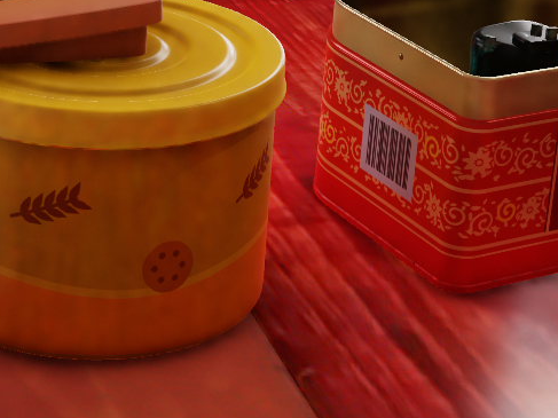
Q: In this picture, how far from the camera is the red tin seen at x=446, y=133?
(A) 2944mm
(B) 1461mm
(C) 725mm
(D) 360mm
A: C
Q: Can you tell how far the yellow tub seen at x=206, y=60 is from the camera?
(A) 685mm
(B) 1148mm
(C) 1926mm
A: A
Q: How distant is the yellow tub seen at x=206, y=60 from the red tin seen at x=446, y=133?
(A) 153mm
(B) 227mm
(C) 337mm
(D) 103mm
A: D
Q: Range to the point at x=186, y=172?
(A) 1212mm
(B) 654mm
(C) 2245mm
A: B
